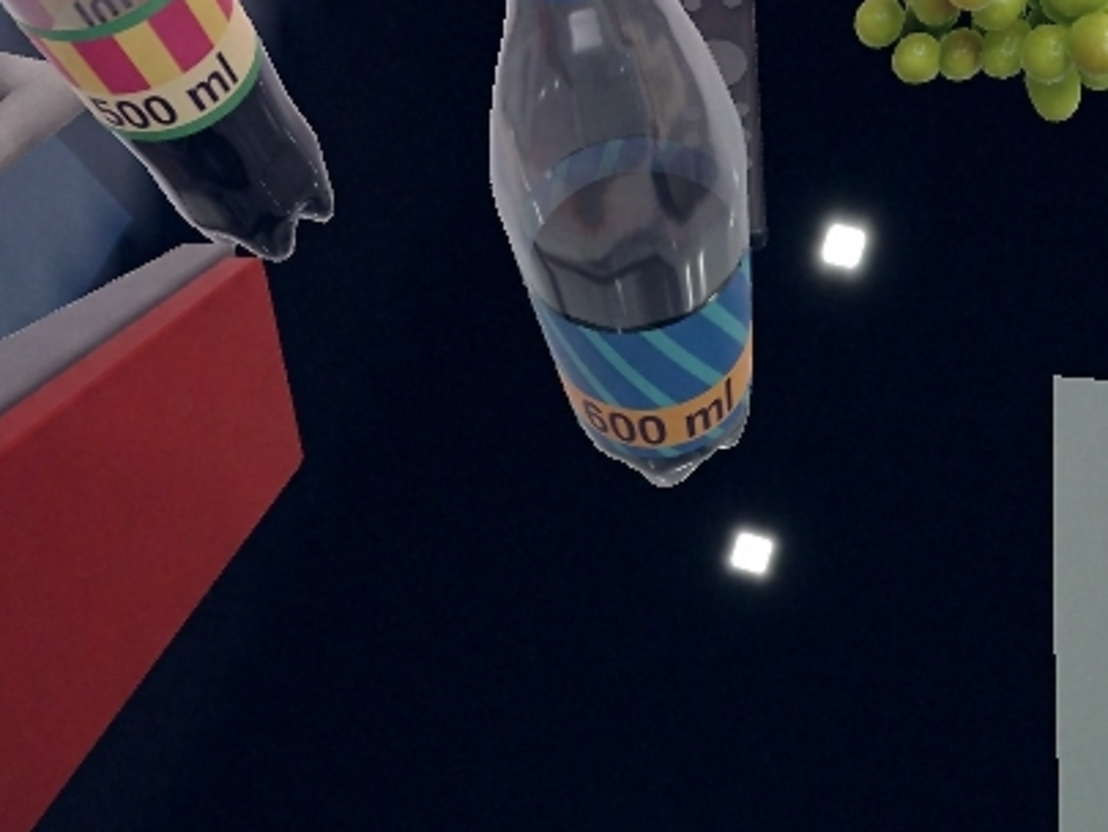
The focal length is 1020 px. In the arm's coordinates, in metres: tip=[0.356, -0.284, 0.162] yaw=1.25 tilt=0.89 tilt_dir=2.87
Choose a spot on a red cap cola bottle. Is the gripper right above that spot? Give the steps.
Red cap cola bottle: at (250, 140)
Spot straight below the gripper: (744, 716)
Gap right in the image ≈ -0.174 m
Gap up in the image ≈ 0.196 m
Image right, in the arm's axes = (cos(yaw), sin(yaw)) = (cos(1.25), sin(1.25)) = (0.315, 0.949)
Image up, in the arm's axes = (-sin(yaw), cos(yaw)) = (-0.949, 0.315)
Move = gap right · image right + gap up · image up = -0.174 · (0.315, 0.949) + 0.196 · (-0.949, 0.315) = (-0.241, -0.103) m
New position = tip + move = (0.356, -0.284) + (-0.241, -0.103) = (0.115, -0.387) m
Length of the move = √((-0.241)² + (-0.103)²) = 0.262 m
Lined up (within 0.02 m)? 0.262 ≥ 0.02, so no
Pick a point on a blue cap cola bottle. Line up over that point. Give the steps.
Blue cap cola bottle: at (652, 231)
Spot straight below the gripper: (744, 716)
Gap right in the image ≈ -0.017 m
Gap up in the image ≈ 0.082 m
Image right, in the arm's axes = (cos(yaw), sin(yaw)) = (cos(1.25), sin(1.25)) = (0.315, 0.949)
Image up, in the arm's axes = (-sin(yaw), cos(yaw)) = (-0.949, 0.315)
Move = gap right · image right + gap up · image up = -0.017 · (0.315, 0.949) + 0.082 · (-0.949, 0.315) = (-0.083, 0.010) m
New position = tip + move = (0.356, -0.284) + (-0.083, 0.010) = (0.273, -0.274) m
Length of the move = √((-0.083)² + 0.010²) = 0.084 m
Lined up already (within 0.02 m)? 0.084 ≥ 0.02, so no
